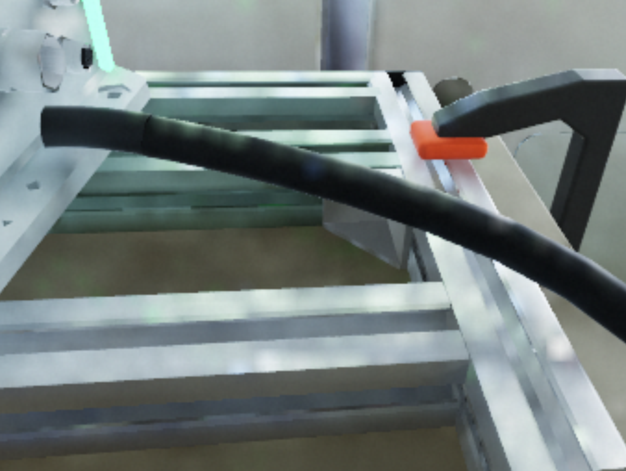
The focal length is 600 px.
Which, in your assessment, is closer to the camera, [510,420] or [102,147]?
[510,420]

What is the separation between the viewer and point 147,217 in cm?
30.5

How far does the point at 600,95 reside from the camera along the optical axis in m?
0.29

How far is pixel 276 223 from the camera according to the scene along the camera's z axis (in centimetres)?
31.3

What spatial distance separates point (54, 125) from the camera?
0.23m

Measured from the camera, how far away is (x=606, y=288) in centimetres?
19.9

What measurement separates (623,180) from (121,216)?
2.261ft

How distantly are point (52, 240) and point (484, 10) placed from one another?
1.656 feet

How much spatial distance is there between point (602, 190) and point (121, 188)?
681mm

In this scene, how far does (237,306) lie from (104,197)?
0.13 meters

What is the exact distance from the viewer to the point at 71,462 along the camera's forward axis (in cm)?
21.8

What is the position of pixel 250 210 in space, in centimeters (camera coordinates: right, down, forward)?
(-3.1, -1.4, 30.7)

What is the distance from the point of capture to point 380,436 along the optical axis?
22.6 centimetres

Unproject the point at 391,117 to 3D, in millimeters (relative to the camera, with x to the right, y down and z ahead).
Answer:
(45, -67, 334)

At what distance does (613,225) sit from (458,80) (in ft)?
1.10

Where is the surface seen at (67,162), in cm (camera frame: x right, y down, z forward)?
(-9.6, -3.0, 23.9)

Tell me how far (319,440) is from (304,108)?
0.20m

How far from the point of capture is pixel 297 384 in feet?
0.67

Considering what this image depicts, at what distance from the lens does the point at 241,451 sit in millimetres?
221
